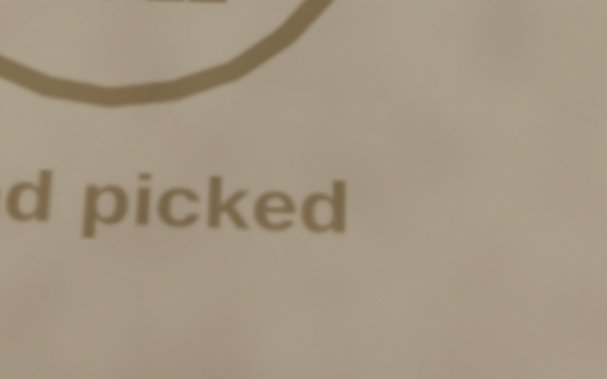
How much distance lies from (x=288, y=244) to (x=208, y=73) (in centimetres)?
2.0

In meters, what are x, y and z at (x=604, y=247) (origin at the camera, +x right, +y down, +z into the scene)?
(0.030, 0.006, 0.140)

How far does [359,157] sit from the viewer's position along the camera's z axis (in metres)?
0.142

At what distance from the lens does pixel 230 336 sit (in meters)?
0.136

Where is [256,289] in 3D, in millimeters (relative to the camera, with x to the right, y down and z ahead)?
(-5, 10, 138)

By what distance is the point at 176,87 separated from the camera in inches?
5.65

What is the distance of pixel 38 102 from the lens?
14.2 cm

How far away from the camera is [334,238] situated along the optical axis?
0.139 m

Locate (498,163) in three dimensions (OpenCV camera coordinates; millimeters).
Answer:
(20, -3, 142)

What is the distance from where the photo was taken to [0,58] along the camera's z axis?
0.144m

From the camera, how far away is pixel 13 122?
14.2 centimetres

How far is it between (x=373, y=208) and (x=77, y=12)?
0.125 feet

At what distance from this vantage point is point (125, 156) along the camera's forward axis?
5.56 inches

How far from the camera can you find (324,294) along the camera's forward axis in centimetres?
13.8
